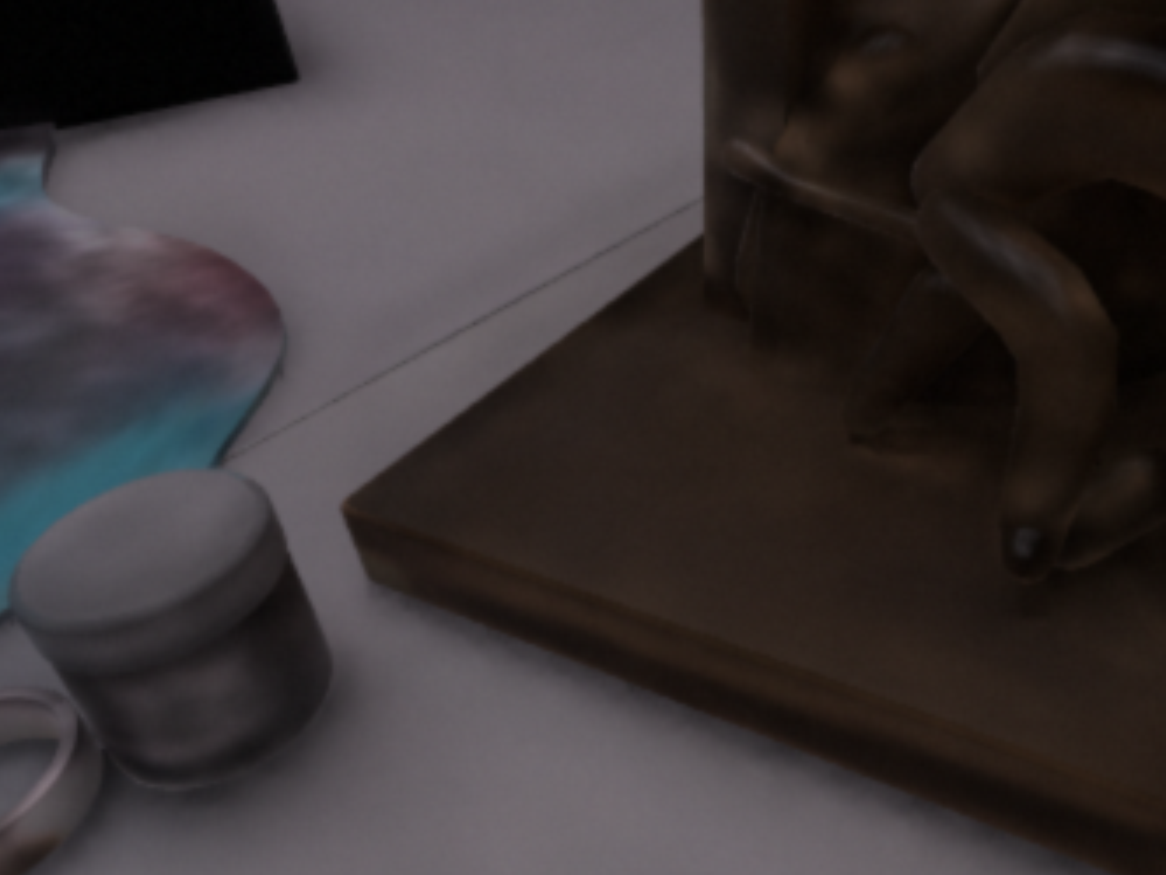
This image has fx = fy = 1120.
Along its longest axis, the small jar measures 7.6 cm.
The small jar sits 24.5 cm from the camera.
